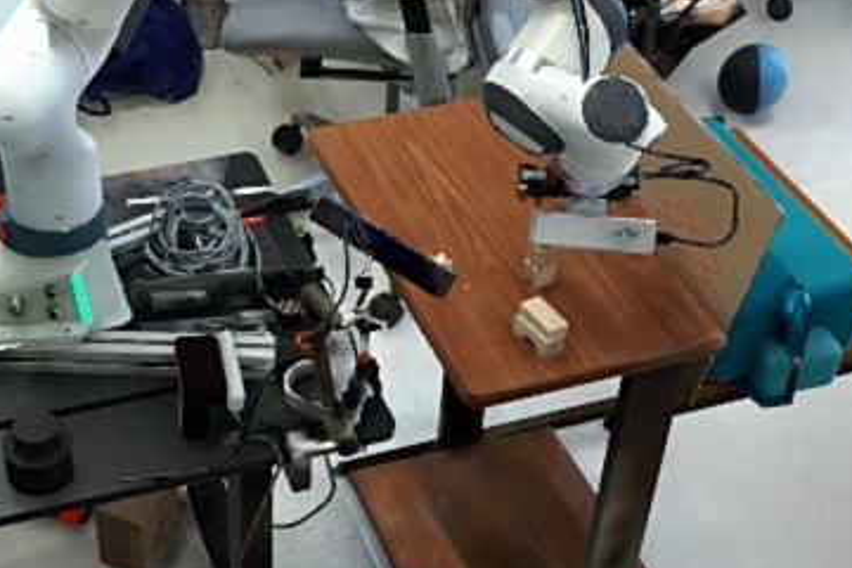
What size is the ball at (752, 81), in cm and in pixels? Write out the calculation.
True size ≈ 16.1 cm
Opposite edges: (752, 45), (752, 115)
Size in pixels = 115 - 45 = 70 px
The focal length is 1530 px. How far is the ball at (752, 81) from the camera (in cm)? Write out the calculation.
Distance = focal length · true size / size in pixels = 1530 · 16.1 / 70 = 351.9 cm
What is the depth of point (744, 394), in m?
1.999
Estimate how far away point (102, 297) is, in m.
1.862
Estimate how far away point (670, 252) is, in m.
2.015
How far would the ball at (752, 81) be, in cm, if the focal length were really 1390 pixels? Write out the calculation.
Distance = focal length · true size / size in pixels = 1390 · 16.1 / 70 = 319.7 cm
